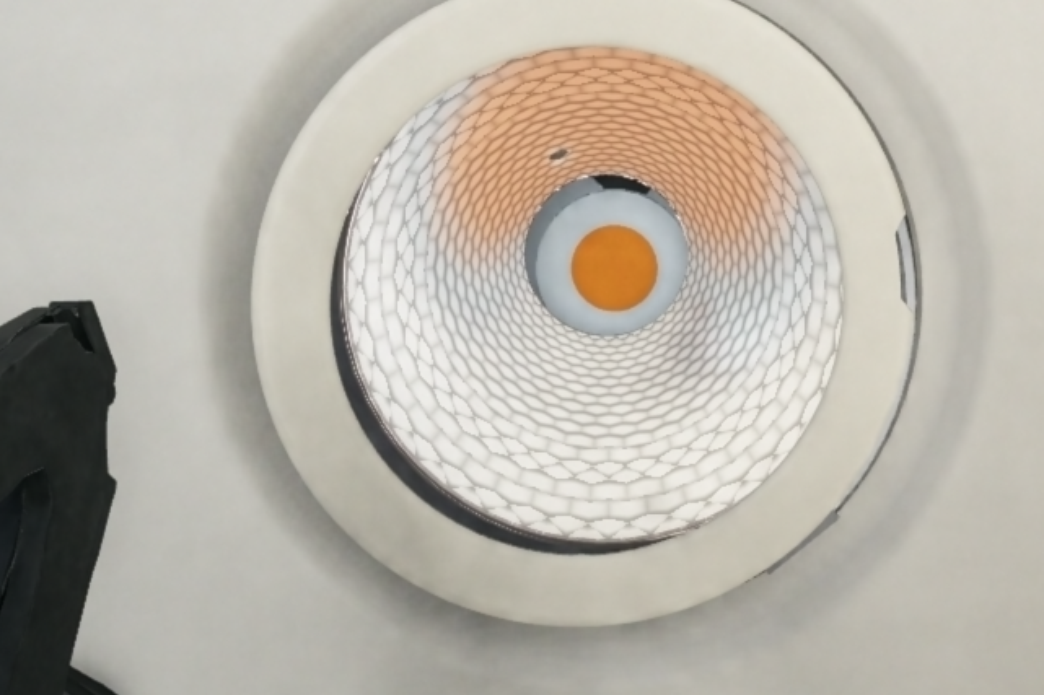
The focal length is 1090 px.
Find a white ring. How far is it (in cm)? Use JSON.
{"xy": [354, 106], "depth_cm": 13.4}
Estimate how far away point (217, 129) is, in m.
0.145
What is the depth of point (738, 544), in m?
0.145
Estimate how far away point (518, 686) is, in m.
0.148
